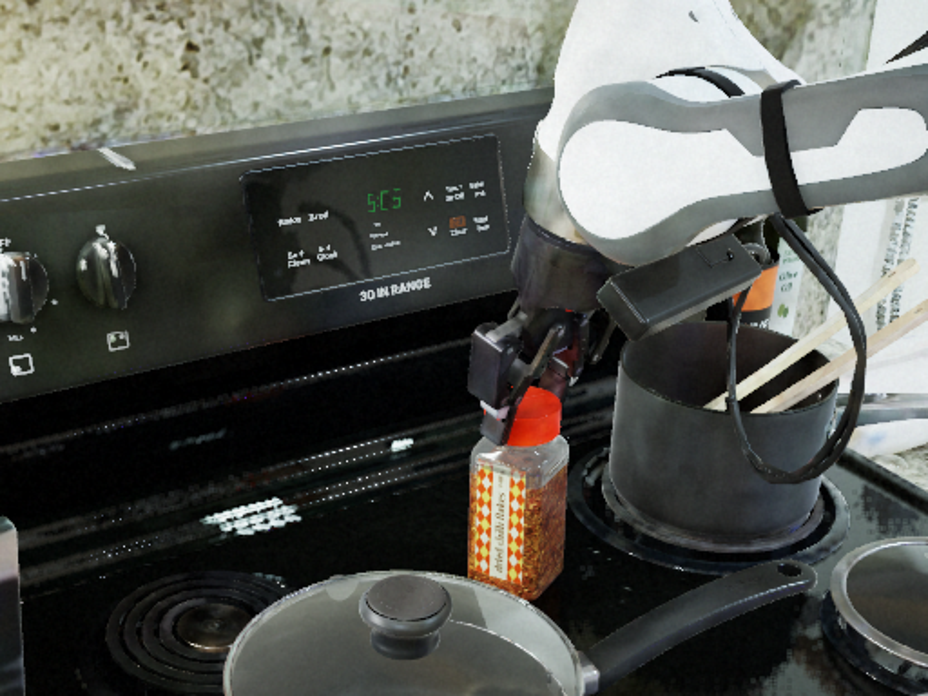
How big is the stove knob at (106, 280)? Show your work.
Actual size ≈ 5.1 cm
Opposite edges: (106, 235), (106, 307)
Apparent size = 307 - 235 = 72 px
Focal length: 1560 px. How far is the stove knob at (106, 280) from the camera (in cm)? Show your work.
Distance = focal length × actual size / apparent size = 1560 × 5.1 / 72 = 110.5 cm
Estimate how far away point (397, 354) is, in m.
1.327
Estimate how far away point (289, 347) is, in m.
1.294
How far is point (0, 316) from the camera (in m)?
1.068
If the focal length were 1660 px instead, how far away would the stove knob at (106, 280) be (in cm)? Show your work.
Distance = focal length × actual size / apparent size = 1660 × 5.1 / 72 = 117.6 cm
